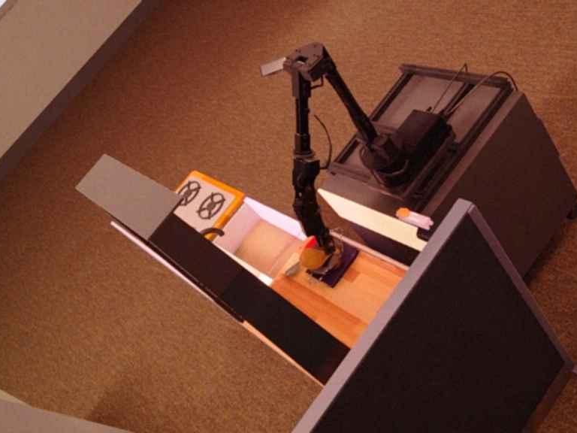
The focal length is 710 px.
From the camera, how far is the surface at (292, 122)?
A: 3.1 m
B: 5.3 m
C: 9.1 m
A: 3.1 m
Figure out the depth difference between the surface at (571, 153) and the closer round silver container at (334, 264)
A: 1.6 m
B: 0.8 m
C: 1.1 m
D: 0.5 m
D: 0.5 m
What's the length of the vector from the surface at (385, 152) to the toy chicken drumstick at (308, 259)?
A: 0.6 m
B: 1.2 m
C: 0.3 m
C: 0.3 m
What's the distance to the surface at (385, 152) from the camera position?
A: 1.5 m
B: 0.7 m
A: 1.5 m
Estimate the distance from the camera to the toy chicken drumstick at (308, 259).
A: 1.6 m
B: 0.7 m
A: 1.6 m
